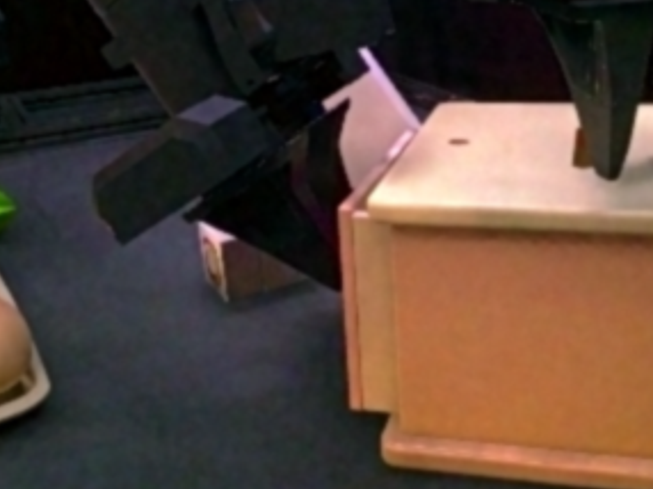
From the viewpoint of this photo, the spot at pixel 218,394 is 40.6 cm away.
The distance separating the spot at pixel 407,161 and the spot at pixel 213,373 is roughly 15.4 cm.
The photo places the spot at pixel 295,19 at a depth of 34.1 cm.
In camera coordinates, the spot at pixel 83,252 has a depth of 58.3 cm.
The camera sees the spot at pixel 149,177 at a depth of 30.8 cm.
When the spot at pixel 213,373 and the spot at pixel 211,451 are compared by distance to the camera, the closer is the spot at pixel 211,451.
